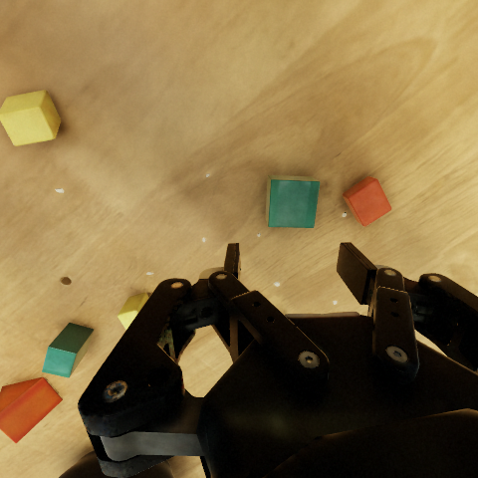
Query: At what distance from the camera does the green block at column 296, row 207 appear? Roughly is fine. Don't use digits.
Result: Twenty centimetres
Query: At what distance from the camera does the red triangular block at column 34, row 394 appear? Roughly is fine. Don't use digits.
Result: Twenty-seven centimetres
Query: At what distance from the camera does the small yellow block at column 28, row 128 appear? Roughly is fine. Don't use digits.
Result: Seventeen centimetres
